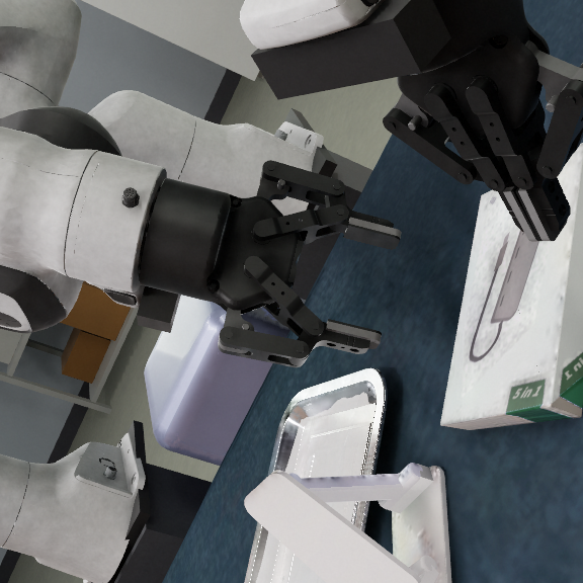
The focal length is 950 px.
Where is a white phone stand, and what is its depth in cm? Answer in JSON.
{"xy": [284, 503], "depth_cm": 61.6}
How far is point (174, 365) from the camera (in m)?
1.201
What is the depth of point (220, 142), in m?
1.021
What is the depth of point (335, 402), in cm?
80.6
